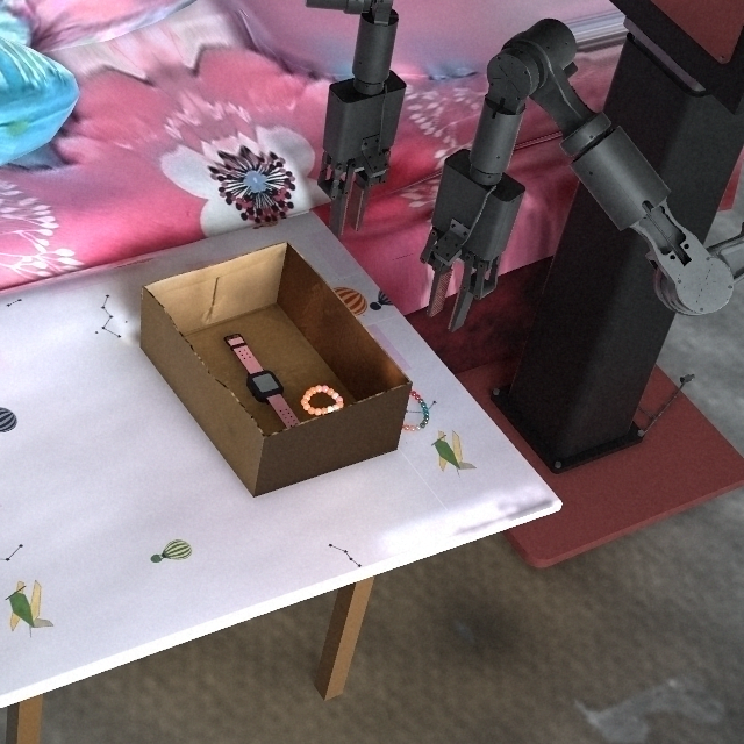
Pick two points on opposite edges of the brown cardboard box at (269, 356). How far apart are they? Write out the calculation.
Actual size ≈ 33.2 cm
Edge pixels: (202, 267), (351, 464)
Apparent size = √((351 - 202)² + (464 - 267)²) = 247 px
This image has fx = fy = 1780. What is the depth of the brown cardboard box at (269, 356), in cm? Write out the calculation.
Depth = focal length × actual size / apparent size = 1780 × 33.2 / 247 = 239.3 cm
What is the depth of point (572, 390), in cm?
281.0
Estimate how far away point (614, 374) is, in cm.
280.2
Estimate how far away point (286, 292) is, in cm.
245.0
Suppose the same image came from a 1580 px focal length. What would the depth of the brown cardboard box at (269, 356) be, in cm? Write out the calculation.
Depth = focal length × actual size / apparent size = 1580 × 33.2 / 247 = 212.4 cm
